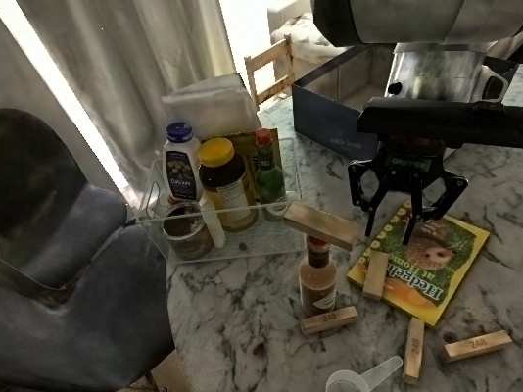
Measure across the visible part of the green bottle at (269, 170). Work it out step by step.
True size ≈ 4.1 cm
Endpoints: (255, 173), (280, 169)
Size in the image = √((280 - 255)² + (173 - 169)²) = 25 px
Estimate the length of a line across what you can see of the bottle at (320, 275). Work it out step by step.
True size ≈ 4.6 cm
Endpoints: (298, 274), (336, 277)
Size in the image = √((336 - 298)² + (277 - 274)²) = 38 px
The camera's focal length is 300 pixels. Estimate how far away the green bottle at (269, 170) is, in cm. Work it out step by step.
Depth = focal length × true size / size in the image = 300 × 4.1 / 25 = 49.2 cm
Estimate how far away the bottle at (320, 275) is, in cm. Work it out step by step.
Depth = focal length × true size / size in the image = 300 × 4.6 / 38 = 36.3 cm
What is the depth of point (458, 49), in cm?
28.7
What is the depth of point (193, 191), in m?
0.535
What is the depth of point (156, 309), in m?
0.870
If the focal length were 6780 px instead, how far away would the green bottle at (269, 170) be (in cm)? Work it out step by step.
Depth = focal length × true size / size in the image = 6780 × 4.1 / 25 = 1111.9 cm
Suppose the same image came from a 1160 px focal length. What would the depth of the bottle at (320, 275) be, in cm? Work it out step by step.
Depth = focal length × true size / size in the image = 1160 × 4.6 / 38 = 140.4 cm
